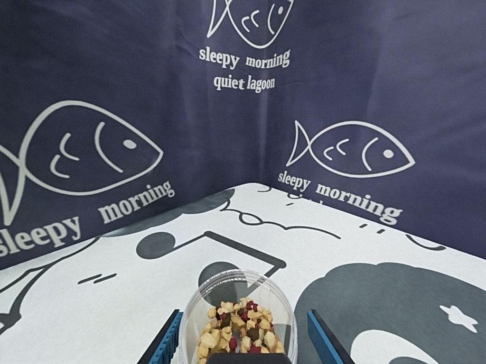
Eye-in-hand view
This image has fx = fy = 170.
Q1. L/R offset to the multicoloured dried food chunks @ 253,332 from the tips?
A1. right by 0.7 centimeters

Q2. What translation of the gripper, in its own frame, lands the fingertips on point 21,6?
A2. left by 23.6 centimeters, up by 29.4 centimeters, forward by 2.1 centimeters

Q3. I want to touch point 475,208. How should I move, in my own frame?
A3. right by 33.7 centimeters, up by 7.8 centimeters, forward by 11.3 centimeters

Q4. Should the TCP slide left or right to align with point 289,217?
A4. right

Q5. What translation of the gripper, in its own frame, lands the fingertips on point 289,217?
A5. right by 9.6 centimeters, up by 5.4 centimeters, forward by 22.3 centimeters

